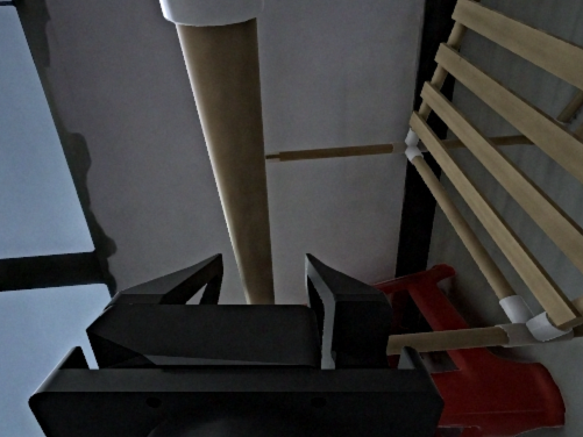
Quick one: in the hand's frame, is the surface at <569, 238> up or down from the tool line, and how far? down 0.6 inches
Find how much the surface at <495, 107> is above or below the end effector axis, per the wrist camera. up 3.3 inches
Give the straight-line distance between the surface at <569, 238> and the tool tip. 10.4 inches
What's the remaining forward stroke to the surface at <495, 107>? 6.8 inches
